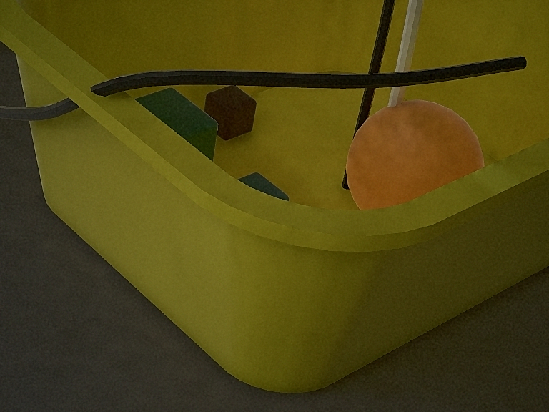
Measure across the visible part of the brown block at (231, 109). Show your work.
Real size ≈ 3.6 cm
Edge pixels: (223, 88), (241, 135)
Size in the image = sqrt((241 - 223)^2 + (135 - 88)^2) = 50 px
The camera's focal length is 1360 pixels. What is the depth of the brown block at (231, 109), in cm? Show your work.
Distance = focal length * real size / size in the image = 1360 * 3.6 / 50 = 97.9 cm
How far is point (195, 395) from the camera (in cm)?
76.0
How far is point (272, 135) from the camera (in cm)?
97.3
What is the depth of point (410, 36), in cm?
84.1
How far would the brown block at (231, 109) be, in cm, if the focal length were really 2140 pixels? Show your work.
Distance = focal length * real size / size in the image = 2140 * 3.6 / 50 = 154.1 cm
